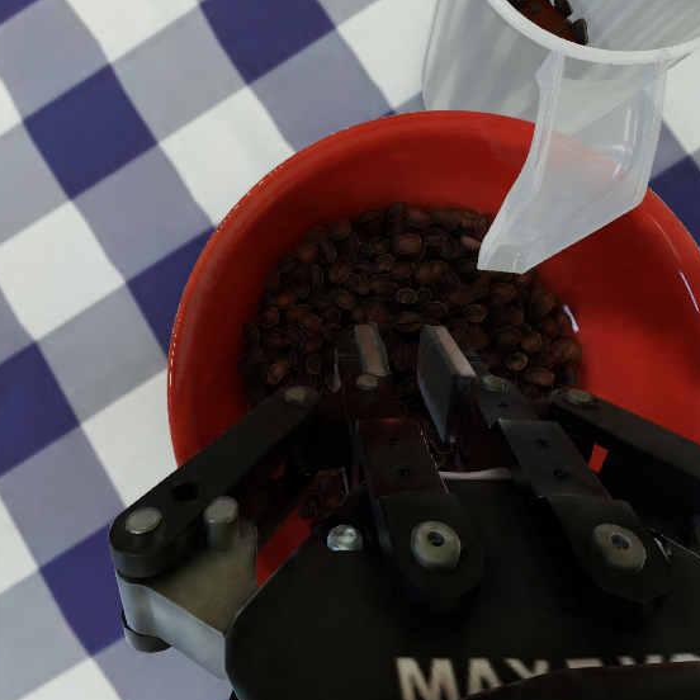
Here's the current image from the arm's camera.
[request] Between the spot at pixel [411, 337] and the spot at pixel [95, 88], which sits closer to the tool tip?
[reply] spot at pixel [411, 337]
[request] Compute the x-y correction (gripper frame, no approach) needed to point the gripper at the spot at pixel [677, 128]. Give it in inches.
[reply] right: 4.6 and up: 2.6
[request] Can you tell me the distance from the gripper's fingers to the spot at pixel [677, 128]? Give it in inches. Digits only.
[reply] 5.9
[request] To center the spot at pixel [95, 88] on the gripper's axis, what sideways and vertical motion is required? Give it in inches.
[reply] left: 4.6 and up: 3.2
